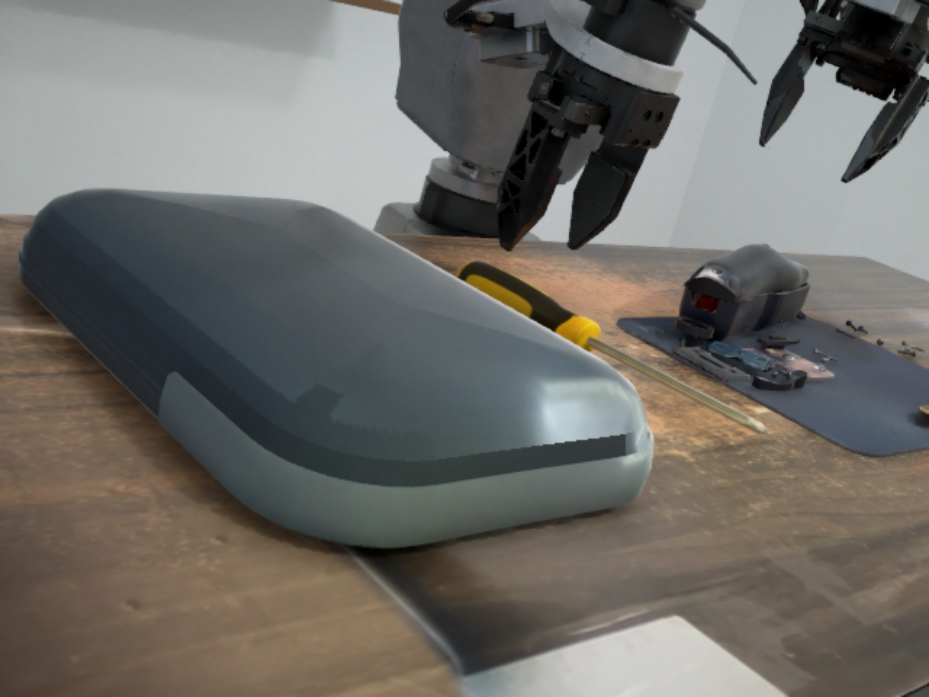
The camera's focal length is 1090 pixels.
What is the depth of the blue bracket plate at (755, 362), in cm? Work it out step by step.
True span ≈ 3.6 cm
Edge pixels: (711, 343), (768, 365)
Apparent span = √((768 - 711)² + (365 - 343)²) = 61 px
Depth = focal length · true span / apparent span = 1090 · 3.6 / 61 = 64.3 cm
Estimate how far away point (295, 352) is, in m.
0.357
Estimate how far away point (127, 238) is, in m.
0.433
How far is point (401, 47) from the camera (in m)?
0.841
